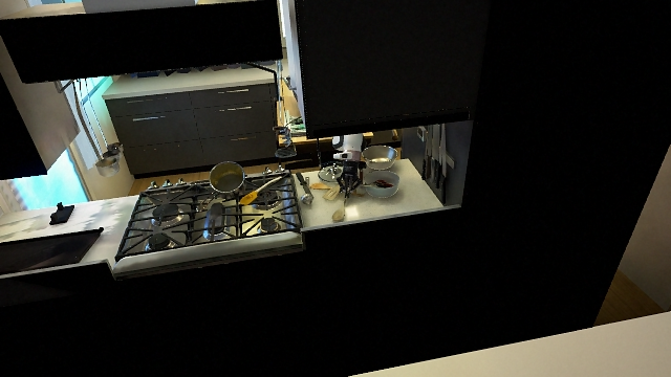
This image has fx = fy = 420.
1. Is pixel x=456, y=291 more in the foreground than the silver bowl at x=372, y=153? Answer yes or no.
Yes.
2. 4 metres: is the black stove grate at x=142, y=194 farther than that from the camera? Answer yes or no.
No.
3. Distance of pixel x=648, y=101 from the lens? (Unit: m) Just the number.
1.65
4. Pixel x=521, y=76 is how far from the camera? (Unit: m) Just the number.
1.49
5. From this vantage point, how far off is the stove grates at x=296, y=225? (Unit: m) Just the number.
1.80
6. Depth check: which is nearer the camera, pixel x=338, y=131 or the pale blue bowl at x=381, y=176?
pixel x=338, y=131
